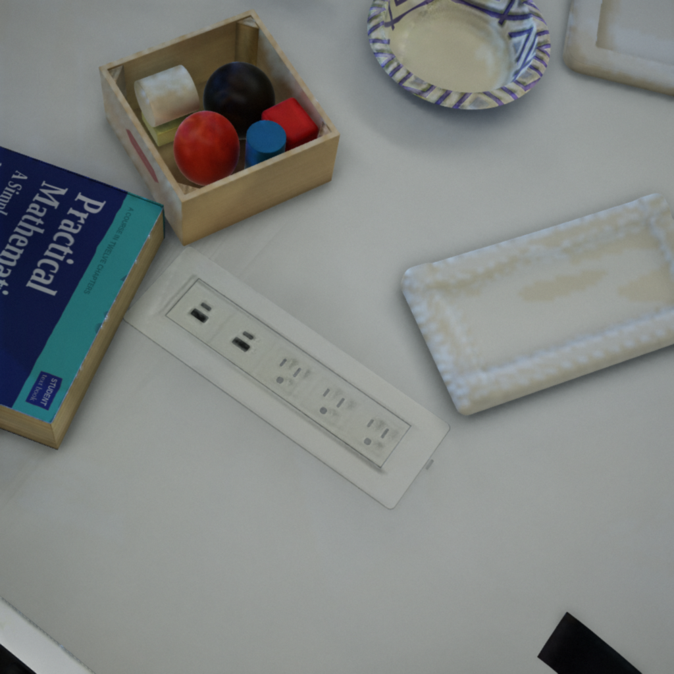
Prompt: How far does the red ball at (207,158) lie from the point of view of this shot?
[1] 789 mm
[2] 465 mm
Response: 1

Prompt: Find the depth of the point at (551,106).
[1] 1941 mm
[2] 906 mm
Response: 2

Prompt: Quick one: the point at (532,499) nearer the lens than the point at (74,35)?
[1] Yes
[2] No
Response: 1

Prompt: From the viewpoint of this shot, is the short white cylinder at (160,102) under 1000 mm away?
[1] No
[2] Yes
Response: 2

